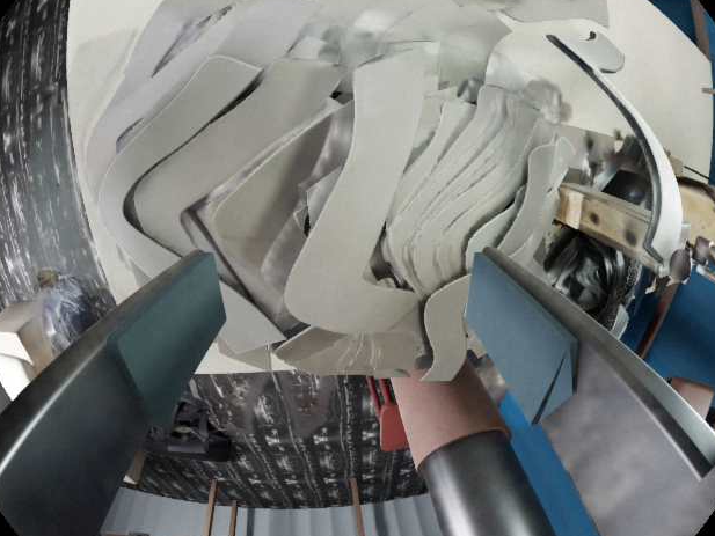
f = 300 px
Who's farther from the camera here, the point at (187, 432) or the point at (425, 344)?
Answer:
point at (187, 432)
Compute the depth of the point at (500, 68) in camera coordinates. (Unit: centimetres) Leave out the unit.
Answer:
23.6
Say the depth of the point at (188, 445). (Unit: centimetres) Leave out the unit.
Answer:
135.6
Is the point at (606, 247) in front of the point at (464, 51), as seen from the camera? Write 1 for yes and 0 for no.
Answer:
0
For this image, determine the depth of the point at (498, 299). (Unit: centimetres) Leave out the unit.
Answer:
6.2
